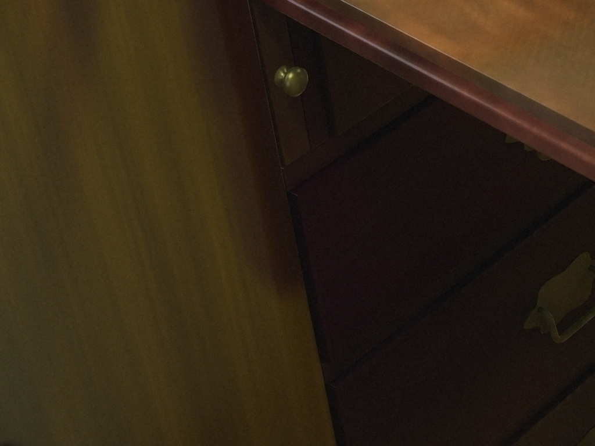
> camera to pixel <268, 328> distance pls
92.0 cm
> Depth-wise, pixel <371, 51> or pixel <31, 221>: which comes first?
pixel <371, 51>
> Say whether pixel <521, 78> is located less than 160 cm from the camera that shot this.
yes
